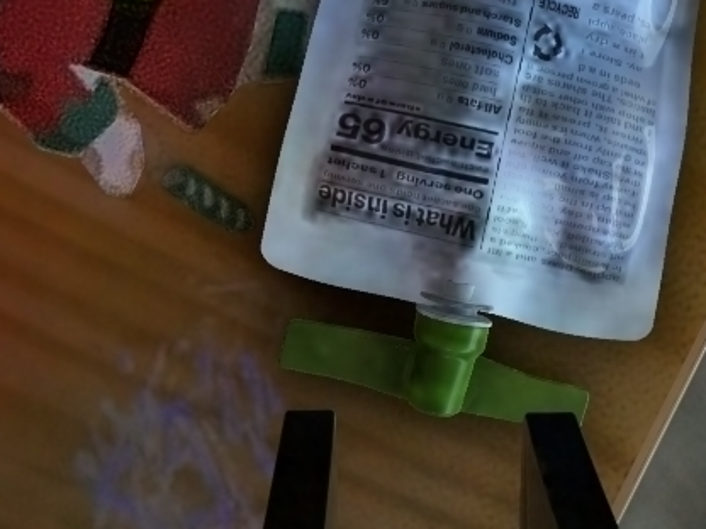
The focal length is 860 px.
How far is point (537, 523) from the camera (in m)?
0.112
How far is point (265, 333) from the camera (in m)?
0.182
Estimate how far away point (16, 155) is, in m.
0.179
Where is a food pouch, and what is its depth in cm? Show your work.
Position in the image: (540, 124)
Edges: (308, 41), (688, 106)
Span in pixels = √((688 − 308)² + (106 − 41)²) = 386 px
Real span ≈ 8.0 cm
Distance from the camera = focal length × real span / span in pixels = 860 × 8.0 / 386 = 17.8 cm
